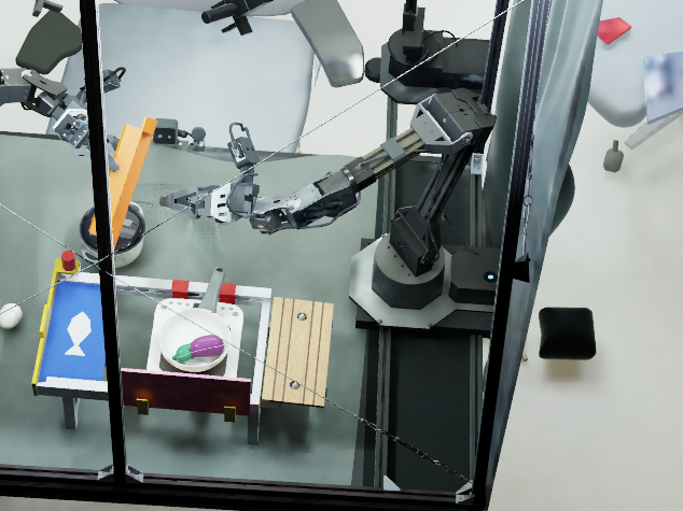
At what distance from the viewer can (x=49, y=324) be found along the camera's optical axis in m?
3.328

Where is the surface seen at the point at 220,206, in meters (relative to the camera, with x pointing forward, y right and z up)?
(3.222, -0.199, 0.081)

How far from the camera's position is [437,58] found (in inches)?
148.97

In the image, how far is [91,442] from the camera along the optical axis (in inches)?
131.07

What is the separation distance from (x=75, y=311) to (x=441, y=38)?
3.133 ft

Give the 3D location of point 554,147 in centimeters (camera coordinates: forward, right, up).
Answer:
(263.8, 28.6, 14.5)

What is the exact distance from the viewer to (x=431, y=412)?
340.2cm

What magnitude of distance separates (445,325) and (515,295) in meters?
0.507

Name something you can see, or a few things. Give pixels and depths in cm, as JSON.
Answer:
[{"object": "toy eggplant", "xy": [186, 353], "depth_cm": 324.6}, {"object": "pink panel", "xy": [192, 392], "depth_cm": 319.8}, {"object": "table", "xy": [70, 409], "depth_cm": 329.1}, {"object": "wooden panel", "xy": [294, 359], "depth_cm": 330.5}]

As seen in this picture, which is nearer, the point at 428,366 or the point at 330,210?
the point at 330,210

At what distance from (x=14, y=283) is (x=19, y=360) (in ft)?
0.551

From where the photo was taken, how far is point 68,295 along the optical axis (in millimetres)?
3360

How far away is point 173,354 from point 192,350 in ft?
0.139

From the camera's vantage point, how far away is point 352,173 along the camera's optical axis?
10.341ft

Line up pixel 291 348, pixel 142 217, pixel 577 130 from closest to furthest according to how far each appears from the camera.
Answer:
pixel 577 130, pixel 291 348, pixel 142 217

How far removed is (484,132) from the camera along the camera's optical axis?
10.460 ft

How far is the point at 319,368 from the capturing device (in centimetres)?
329.9

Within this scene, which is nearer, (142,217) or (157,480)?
(157,480)
